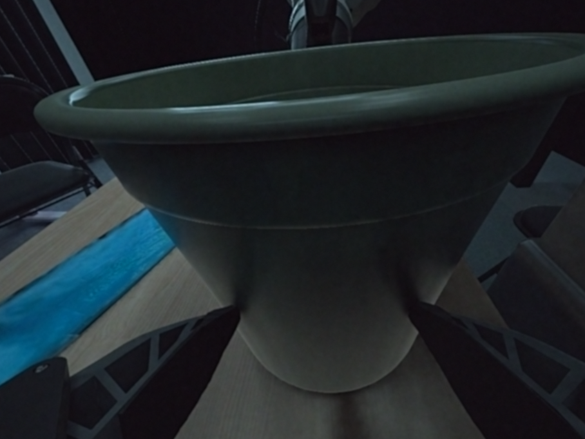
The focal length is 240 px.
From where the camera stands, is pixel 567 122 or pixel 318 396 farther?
pixel 567 122

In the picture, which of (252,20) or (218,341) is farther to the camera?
(252,20)

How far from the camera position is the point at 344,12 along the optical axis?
0.930 ft

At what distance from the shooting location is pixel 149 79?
0.15 m

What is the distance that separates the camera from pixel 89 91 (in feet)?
0.36

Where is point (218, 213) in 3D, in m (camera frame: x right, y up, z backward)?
(-0.019, 0.001, -0.064)

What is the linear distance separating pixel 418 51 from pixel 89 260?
41.8 cm

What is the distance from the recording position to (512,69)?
11.4cm

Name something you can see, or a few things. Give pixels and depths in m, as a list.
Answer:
- green waste bin [303, 160]: 0.050 m

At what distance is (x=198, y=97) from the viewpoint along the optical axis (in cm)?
18.6

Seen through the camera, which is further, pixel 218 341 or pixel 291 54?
pixel 291 54

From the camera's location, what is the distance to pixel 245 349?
0.716 feet

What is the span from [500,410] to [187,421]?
0.20 meters

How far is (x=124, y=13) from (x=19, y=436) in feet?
5.93

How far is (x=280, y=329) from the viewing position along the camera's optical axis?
0.370ft

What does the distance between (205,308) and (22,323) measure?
0.18 meters

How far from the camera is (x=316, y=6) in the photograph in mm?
214

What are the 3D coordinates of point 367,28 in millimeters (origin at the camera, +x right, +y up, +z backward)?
(373, 929, -1179)
